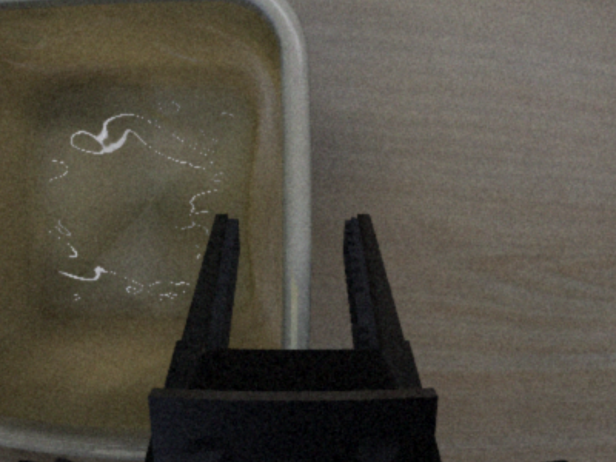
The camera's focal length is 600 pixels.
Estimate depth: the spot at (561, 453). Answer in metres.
0.347 metres
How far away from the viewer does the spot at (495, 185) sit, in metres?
0.328 metres
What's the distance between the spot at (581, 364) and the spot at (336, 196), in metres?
0.185 metres
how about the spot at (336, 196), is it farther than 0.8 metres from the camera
No
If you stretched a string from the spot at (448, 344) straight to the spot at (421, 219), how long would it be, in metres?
0.074 metres
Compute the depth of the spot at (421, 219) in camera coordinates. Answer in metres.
0.328 metres
